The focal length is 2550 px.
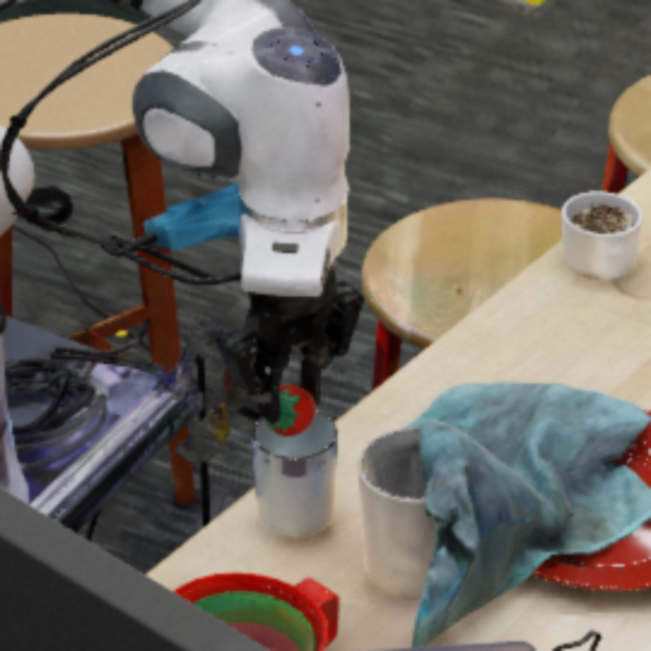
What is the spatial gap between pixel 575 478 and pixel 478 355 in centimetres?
22.8

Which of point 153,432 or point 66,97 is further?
point 66,97

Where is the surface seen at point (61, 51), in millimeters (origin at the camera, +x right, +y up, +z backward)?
(-363, 376, -3537)

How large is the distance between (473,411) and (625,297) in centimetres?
26.1

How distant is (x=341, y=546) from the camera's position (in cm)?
221.2

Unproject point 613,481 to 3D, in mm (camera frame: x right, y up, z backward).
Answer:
(258, -139, -2275)

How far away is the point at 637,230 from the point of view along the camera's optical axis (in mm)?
2529

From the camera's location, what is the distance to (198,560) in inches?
86.45

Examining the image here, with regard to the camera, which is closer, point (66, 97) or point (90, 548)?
point (90, 548)

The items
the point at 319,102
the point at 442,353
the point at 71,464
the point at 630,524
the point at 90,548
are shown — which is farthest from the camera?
the point at 71,464

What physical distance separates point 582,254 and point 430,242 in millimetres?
642

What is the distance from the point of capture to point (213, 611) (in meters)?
2.060

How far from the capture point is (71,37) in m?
3.570

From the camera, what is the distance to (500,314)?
8.193 feet

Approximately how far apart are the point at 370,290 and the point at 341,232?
1.028 meters

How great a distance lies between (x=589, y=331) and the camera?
2.475 meters

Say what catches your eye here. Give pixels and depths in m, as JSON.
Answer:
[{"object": "white cup", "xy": [391, 565], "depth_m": 2.128}, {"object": "teal cloth", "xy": [526, 497], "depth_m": 2.149}]

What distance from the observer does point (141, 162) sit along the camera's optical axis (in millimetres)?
3453
